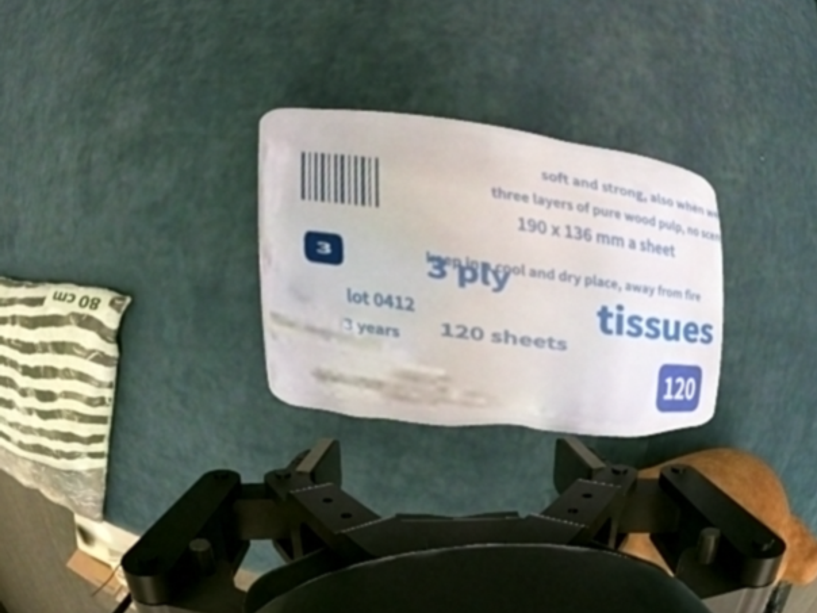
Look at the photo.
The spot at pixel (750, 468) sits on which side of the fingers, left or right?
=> Hmm, right.
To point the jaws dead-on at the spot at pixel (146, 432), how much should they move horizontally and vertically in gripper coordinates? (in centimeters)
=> You'd move 23.2 centimeters left and 4.1 centimeters down.
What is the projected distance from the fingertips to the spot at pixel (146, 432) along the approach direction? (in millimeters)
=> About 108 millimeters along the axis.
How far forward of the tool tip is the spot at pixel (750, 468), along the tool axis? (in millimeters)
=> About 20 millimeters, forward only.
